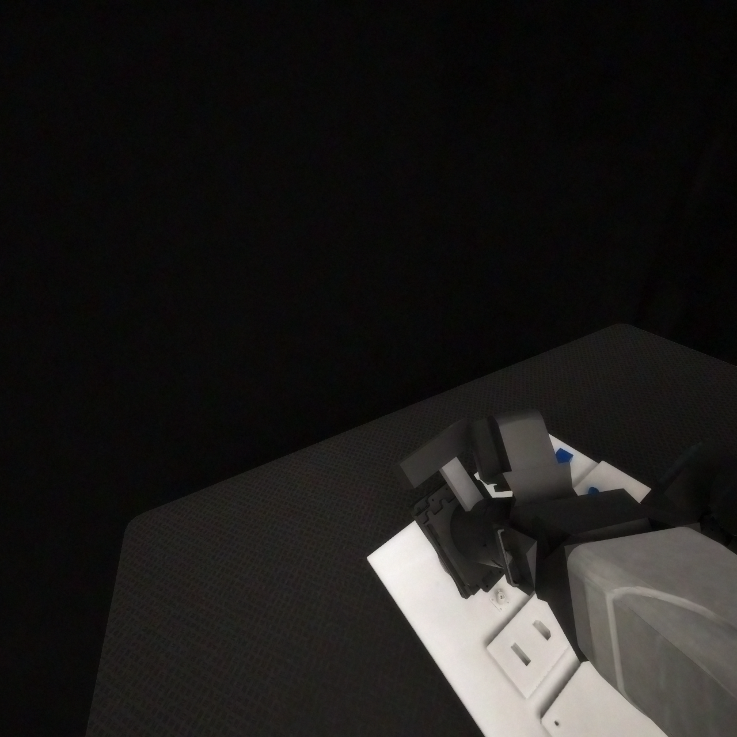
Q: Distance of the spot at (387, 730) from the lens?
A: Approx. 33.0 cm.
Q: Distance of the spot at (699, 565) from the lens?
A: Approx. 13.1 cm.
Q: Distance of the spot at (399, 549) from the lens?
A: Approx. 46.4 cm.
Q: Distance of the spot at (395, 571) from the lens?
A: Approx. 44.1 cm.
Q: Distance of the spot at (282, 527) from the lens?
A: Approx. 51.7 cm.
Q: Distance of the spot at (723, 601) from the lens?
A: Approx. 11.4 cm.
